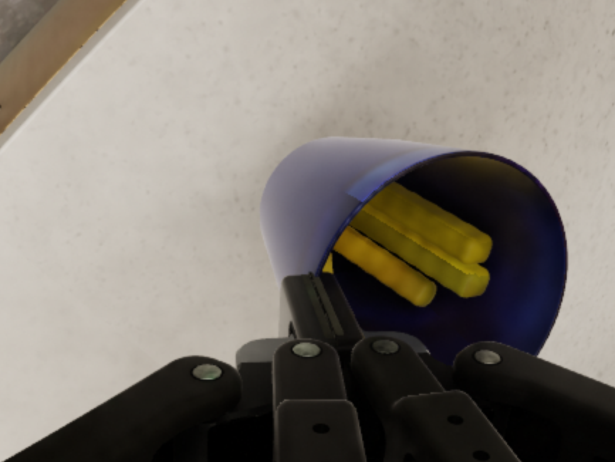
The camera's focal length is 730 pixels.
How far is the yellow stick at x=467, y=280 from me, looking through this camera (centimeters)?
roughly 22 centimeters
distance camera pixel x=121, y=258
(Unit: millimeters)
roughly 287 millimeters
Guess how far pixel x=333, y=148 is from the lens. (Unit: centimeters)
roughly 22 centimeters
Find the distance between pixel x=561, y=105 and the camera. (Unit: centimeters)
roughly 34 centimeters
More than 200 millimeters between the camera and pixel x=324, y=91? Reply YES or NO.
YES
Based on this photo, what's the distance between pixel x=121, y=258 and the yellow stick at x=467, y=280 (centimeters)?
roughly 14 centimeters
